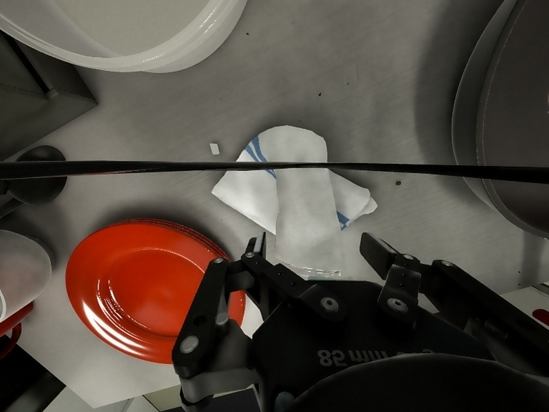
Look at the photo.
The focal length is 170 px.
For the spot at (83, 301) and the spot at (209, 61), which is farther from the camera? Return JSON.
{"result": "spot at (83, 301)"}

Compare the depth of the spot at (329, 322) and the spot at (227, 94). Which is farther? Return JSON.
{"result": "spot at (227, 94)"}

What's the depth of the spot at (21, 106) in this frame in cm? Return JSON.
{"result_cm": 16.0}

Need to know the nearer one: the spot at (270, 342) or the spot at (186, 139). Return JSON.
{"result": "spot at (270, 342)"}

